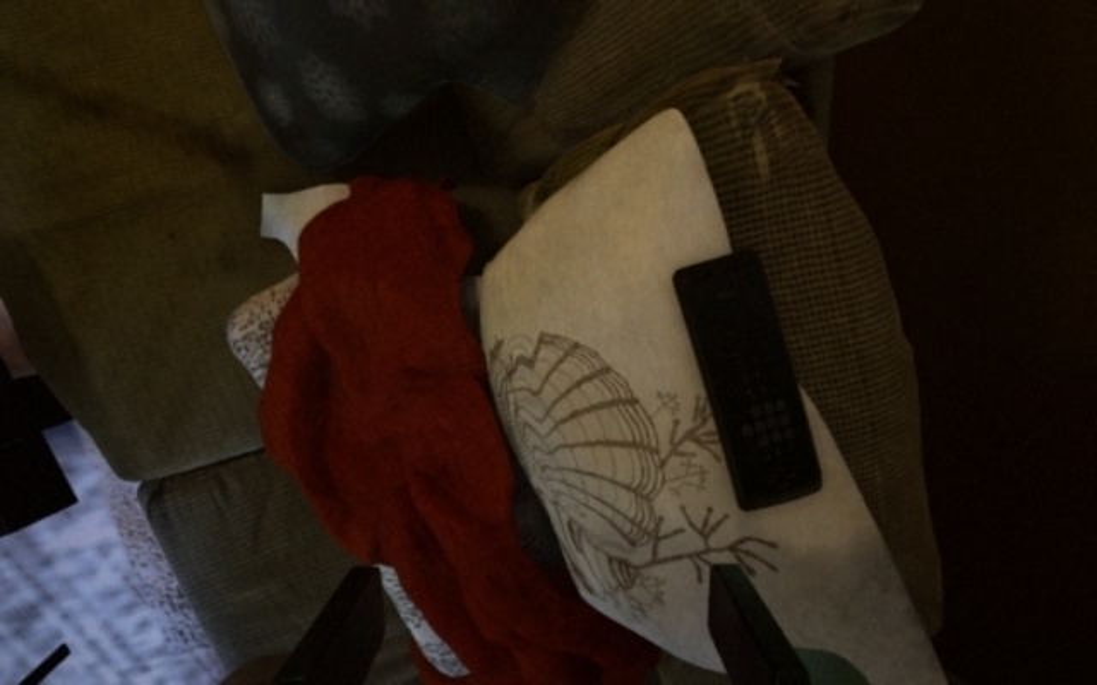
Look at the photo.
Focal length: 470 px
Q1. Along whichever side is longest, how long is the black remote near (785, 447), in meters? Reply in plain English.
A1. The longest side of the black remote near (785, 447) is approximately 0.155 m.

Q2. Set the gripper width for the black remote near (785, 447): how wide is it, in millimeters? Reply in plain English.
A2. A gripper closing on the black remote near (785, 447) needs an opening of about 53 mm.

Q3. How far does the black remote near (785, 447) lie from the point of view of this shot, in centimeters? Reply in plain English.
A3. Measured from the camera, the black remote near (785, 447) is 28.4 cm away.

